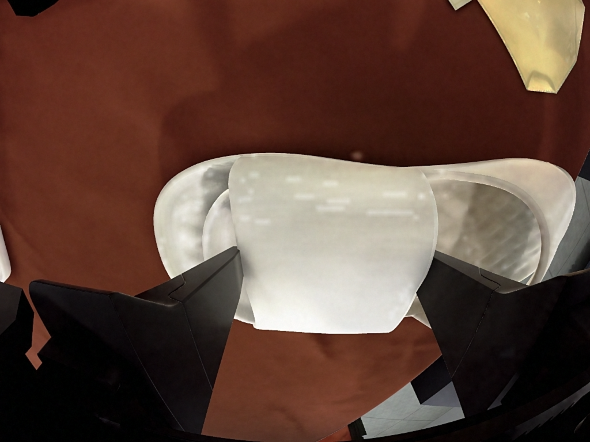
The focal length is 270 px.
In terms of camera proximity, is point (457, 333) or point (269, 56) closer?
point (457, 333)

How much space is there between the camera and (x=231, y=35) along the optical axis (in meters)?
0.11

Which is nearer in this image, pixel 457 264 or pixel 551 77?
pixel 457 264

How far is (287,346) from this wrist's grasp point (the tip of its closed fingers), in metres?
0.12

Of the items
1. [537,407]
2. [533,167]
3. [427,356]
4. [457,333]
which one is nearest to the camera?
[537,407]

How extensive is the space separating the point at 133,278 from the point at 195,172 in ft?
0.33

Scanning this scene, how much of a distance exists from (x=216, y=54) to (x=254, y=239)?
0.308 ft

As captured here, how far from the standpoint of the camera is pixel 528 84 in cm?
12.5

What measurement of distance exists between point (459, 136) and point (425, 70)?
0.151 feet

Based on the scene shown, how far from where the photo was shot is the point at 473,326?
64 mm

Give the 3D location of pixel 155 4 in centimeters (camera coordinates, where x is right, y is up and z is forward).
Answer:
(-7.3, 11.3, 9.6)

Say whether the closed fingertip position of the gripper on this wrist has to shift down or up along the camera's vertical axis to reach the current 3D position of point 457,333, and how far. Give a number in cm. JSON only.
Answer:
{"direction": "down", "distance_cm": 2.1}

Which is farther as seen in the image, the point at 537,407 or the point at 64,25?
the point at 64,25

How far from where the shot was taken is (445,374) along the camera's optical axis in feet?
0.92

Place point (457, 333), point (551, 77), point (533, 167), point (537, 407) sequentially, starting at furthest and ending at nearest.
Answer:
point (551, 77) → point (533, 167) → point (457, 333) → point (537, 407)

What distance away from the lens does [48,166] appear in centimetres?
12.2

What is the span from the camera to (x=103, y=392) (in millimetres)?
36

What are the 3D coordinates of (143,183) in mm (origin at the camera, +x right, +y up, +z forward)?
(-86, 21, 136)

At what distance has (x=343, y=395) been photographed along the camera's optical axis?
23.8 centimetres

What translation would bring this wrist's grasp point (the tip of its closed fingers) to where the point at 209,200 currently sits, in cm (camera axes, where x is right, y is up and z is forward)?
(-5.3, 2.5, 1.5)

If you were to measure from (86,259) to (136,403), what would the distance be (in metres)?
0.16

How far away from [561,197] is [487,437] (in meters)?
0.12

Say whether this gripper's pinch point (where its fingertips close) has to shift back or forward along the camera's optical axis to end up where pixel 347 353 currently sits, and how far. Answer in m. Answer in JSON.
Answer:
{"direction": "forward", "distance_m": 0.096}

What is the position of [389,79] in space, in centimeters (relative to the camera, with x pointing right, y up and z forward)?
(5.1, 7.6, 12.5)

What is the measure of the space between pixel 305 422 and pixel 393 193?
30.4 cm

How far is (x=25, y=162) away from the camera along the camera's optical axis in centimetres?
11.7

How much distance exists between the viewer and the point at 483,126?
0.14 metres
